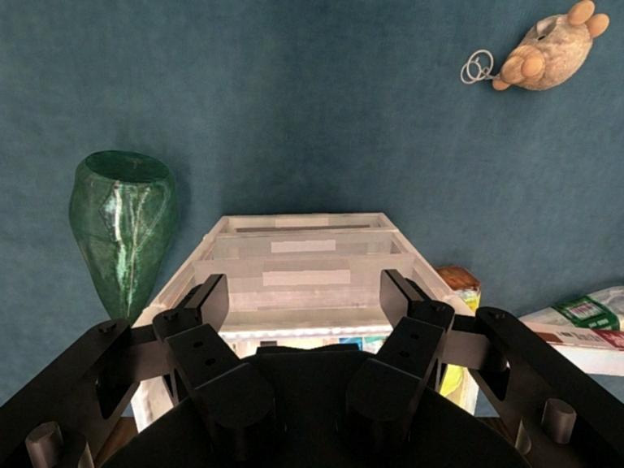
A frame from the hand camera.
Q: which is deeper the point at (299, 171) or the point at (413, 296)
A: point at (299, 171)
Q: How far is the beige plush keychain @ (552, 36) located from the point at (195, 201) in meters? Digits only.
A: 0.406
Q: Compute the norm of the vector from the point at (507, 205) to the point at (284, 203). Report lengths in meters. Digits only.
A: 0.302
Q: distance camera the beige plush keychain @ (552, 36)
Report lengths in meters. Digits only.
A: 0.251
Q: Based on this photo, what's the distance between the point at (299, 171) and the point at (569, 36) in meters? Digits only.
A: 0.281
Q: Which is the more distant of the point at (284, 203) and the point at (459, 340)?
A: point at (284, 203)
Q: The point at (413, 296) and the point at (459, 340): distance in meters? Digits only.
A: 0.022
Q: Quick one: the point at (507, 205) or the point at (569, 36), which is farther out from the camera?
A: point at (507, 205)
